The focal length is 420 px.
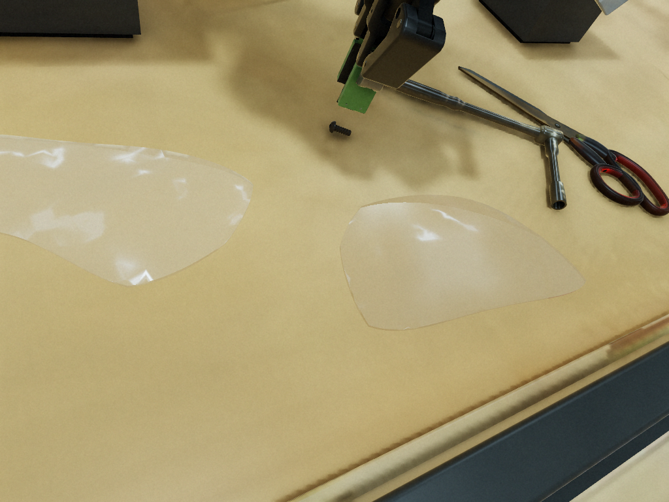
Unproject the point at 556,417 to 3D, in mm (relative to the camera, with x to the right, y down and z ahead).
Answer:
(85, 64, 162)

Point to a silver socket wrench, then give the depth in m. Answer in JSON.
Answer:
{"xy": [414, 89], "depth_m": 0.426}

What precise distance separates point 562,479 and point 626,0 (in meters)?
0.252

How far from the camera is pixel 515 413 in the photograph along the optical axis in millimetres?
225

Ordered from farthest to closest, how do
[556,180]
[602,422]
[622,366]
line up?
[556,180], [622,366], [602,422]

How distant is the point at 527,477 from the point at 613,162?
421 millimetres

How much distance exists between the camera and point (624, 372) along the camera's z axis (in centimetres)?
18.3

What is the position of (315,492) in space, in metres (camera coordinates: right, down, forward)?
(-0.008, 0.102, 0.179)

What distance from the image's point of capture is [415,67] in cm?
25.8

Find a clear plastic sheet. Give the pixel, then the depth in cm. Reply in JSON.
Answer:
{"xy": [53, 206], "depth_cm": 25.4}

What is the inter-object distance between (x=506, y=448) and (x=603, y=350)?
0.518ft

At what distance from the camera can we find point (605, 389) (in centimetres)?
17.5

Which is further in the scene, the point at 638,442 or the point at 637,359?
the point at 638,442

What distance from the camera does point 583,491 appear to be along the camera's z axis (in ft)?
0.684

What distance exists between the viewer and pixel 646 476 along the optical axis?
224mm

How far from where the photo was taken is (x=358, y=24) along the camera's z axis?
0.306 meters

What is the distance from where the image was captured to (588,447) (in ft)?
0.519

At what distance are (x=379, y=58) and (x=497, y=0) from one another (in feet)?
1.520

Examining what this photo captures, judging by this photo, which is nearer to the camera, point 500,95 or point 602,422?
point 602,422
